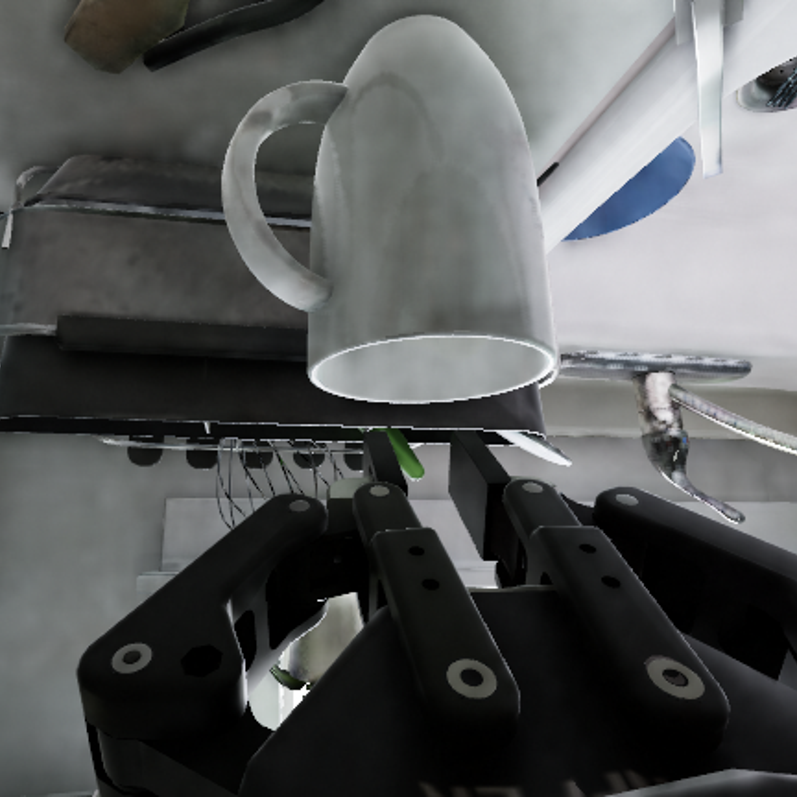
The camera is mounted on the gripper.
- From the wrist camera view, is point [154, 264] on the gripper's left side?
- Yes.
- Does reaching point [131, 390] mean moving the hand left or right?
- Left.
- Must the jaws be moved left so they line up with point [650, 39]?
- No.
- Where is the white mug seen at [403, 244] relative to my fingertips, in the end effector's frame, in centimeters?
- Left by 0.2 cm / up by 6.3 cm / forward by 3.3 cm.
